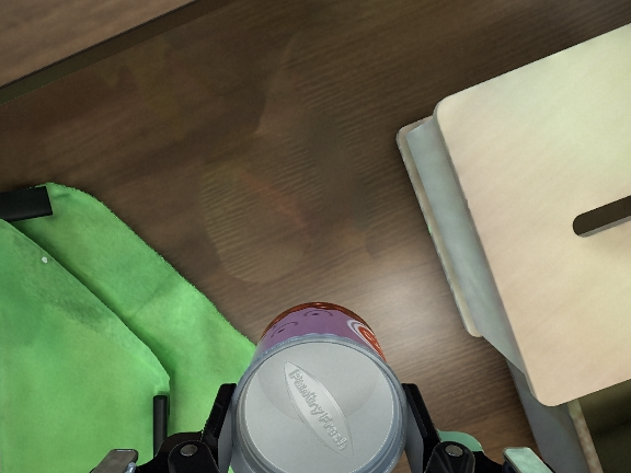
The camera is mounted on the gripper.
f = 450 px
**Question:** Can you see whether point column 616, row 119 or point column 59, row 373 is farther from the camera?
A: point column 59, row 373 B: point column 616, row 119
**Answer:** A

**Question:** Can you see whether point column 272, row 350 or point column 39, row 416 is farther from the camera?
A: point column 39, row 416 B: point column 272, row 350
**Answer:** A

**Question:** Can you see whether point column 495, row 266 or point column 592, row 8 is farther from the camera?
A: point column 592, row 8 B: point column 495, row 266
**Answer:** A

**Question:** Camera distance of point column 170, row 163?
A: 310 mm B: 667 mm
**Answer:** A

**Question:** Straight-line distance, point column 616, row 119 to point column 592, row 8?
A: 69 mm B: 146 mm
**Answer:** B

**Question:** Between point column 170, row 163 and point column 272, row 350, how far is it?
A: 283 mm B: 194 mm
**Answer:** B

